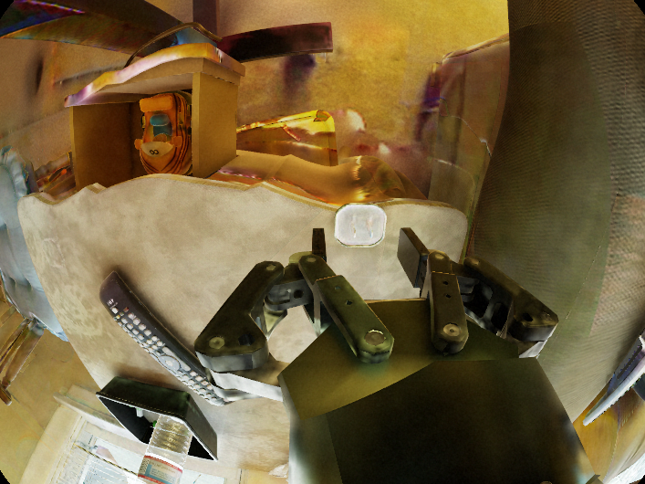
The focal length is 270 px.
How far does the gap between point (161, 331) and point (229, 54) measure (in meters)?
0.58

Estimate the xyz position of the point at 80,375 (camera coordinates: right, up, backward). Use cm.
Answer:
(-93.0, -50.9, -65.8)

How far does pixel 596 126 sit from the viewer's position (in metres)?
0.09

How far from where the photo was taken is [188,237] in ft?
0.70

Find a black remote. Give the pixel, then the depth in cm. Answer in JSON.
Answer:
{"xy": [158, 341], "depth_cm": 23.6}

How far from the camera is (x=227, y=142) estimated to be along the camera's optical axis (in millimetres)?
307

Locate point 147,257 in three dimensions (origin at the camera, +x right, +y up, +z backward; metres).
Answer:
(-0.166, -0.015, -0.221)

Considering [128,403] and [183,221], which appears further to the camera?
[128,403]

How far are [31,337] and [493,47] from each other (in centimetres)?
120.7

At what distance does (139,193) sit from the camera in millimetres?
194

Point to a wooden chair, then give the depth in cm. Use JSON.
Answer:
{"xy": [31, 337], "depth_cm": 37.0}

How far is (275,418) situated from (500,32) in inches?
44.76

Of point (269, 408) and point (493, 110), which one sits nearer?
point (269, 408)

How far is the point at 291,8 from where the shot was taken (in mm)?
549

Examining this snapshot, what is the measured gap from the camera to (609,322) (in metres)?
0.10

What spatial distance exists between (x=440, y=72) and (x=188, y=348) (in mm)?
824

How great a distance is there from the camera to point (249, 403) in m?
0.32

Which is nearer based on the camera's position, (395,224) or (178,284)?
(395,224)

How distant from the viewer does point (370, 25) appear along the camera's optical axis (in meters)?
0.57

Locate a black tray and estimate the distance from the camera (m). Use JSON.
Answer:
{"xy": [178, 403], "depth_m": 0.287}
